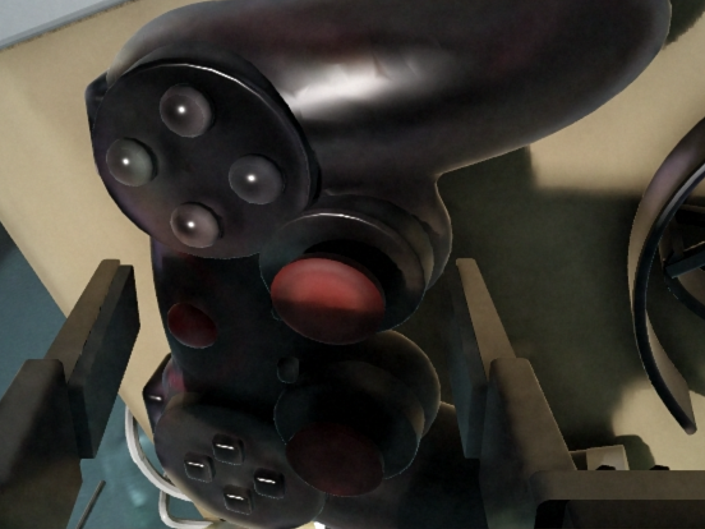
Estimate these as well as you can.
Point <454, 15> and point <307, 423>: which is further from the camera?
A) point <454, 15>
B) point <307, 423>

B)

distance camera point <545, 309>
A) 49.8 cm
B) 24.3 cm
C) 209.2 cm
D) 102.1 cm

B)

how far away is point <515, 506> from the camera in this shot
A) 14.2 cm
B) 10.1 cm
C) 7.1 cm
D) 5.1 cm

A)

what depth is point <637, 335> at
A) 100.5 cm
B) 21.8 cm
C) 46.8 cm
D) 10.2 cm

B)

